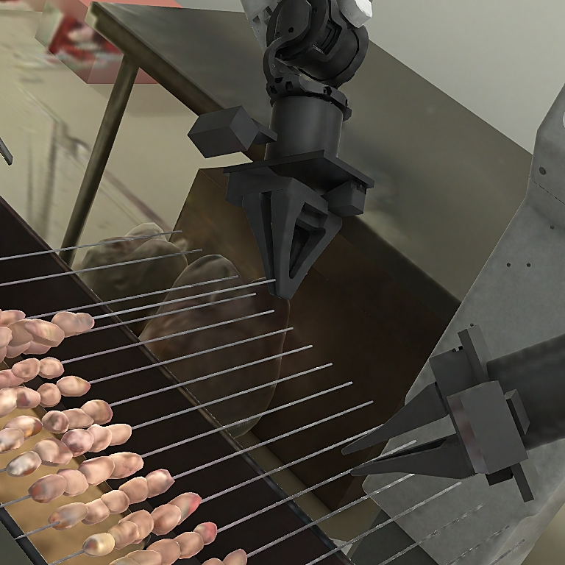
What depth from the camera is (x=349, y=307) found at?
227.5 cm

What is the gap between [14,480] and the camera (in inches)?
29.57

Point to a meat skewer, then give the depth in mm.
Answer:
[61,326], 664 mm

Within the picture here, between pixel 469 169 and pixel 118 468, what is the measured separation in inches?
63.56

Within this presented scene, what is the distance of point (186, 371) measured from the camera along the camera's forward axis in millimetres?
2143

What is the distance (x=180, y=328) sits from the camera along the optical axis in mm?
2153

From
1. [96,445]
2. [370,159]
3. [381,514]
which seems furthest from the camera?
[370,159]

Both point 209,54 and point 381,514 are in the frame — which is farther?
point 209,54

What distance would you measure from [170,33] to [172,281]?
0.525 meters

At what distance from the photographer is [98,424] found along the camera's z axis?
70.0 centimetres

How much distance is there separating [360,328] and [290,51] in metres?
1.439

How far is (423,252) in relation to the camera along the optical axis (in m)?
1.750

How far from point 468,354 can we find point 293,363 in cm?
178.4

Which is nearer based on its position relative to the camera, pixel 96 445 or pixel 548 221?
pixel 96 445

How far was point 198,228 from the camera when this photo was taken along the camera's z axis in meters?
2.520

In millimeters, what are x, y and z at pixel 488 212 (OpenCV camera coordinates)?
(379, -128, 2010)

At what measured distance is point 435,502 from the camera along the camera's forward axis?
116.1 centimetres

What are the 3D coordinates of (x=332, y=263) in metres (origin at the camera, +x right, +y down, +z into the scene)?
(0.108, -0.042, 2.373)
